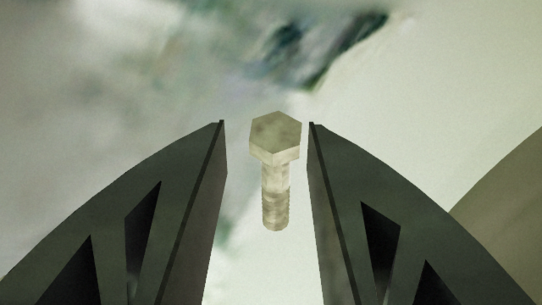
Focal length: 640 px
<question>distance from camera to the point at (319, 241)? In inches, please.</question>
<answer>3.5</answer>
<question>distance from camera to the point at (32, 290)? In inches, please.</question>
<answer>2.6</answer>
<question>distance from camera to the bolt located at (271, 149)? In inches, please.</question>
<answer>4.2</answer>
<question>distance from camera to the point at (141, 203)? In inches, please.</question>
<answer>3.1</answer>
